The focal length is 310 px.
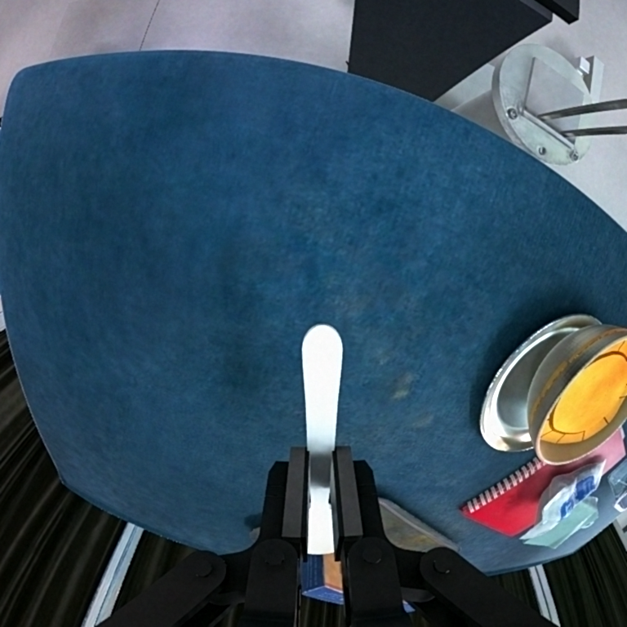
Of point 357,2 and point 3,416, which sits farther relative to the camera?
point 3,416

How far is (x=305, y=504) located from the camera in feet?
0.255

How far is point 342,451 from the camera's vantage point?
9.7 cm

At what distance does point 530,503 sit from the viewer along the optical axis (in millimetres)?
270

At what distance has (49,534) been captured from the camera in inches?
11.61

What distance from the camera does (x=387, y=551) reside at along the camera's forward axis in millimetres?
62

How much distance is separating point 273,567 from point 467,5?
1.076ft

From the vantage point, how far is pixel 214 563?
57 mm

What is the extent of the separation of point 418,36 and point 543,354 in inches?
12.38

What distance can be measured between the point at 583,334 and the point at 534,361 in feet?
0.172

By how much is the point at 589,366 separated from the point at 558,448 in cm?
8.6

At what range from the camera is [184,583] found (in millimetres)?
51

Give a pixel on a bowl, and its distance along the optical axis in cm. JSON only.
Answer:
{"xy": [593, 442], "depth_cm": 16.8}

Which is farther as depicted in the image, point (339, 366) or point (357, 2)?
point (357, 2)

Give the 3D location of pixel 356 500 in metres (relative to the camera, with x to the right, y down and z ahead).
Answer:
(0.013, 0.055, 0.079)

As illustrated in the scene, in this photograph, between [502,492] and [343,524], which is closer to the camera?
[343,524]

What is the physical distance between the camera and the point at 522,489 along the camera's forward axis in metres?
0.256

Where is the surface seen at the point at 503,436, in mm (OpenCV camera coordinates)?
(171, 111, 227)
